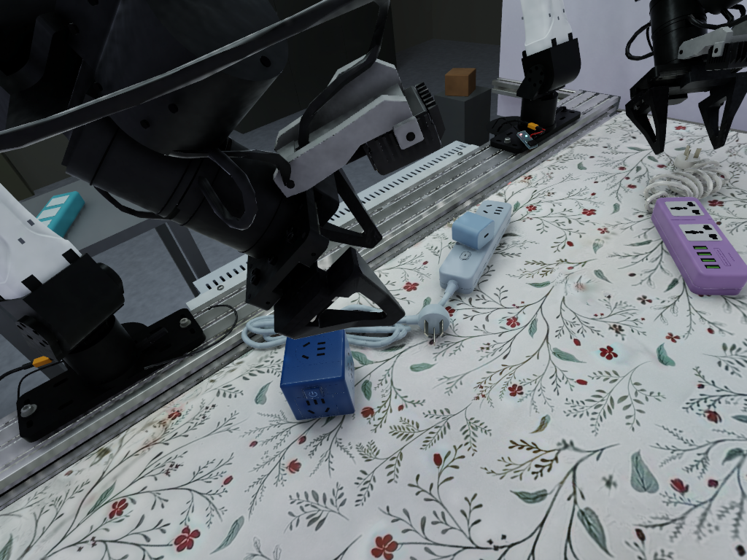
width across the light blue plug at (462, 230):
5 centimetres
viewer distance to the dark blue cube:
39 centimetres
